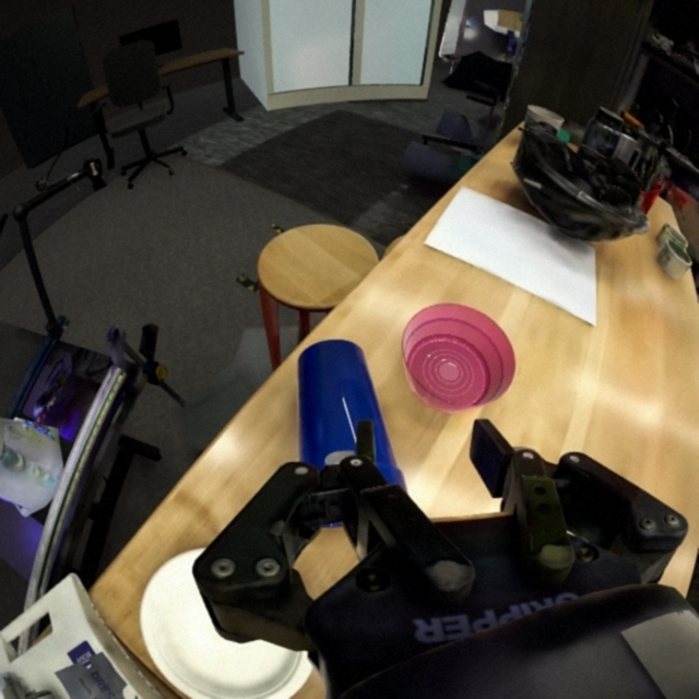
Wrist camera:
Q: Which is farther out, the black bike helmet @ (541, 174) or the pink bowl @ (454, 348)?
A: the black bike helmet
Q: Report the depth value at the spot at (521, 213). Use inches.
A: 21.7 inches
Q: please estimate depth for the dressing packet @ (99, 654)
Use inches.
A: 6.4 inches
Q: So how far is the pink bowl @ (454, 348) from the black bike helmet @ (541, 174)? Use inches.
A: 13.5 inches
